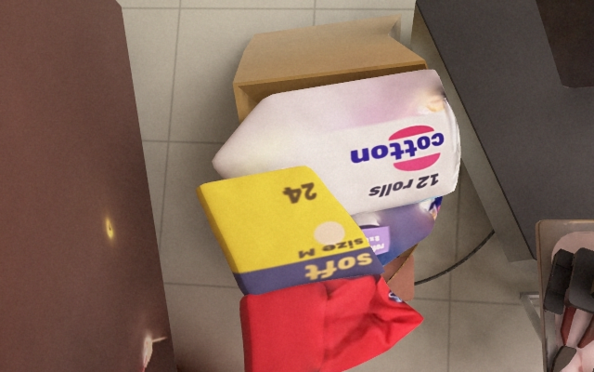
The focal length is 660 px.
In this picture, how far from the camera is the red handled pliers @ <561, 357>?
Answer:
0.759 m
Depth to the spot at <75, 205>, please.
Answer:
1.042 m
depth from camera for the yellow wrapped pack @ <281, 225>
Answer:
0.838 m
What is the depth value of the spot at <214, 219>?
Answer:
0.858 m
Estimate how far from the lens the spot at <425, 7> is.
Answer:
1.148 m
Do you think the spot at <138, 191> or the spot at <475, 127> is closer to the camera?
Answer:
the spot at <475, 127>
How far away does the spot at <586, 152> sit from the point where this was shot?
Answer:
1.080 m
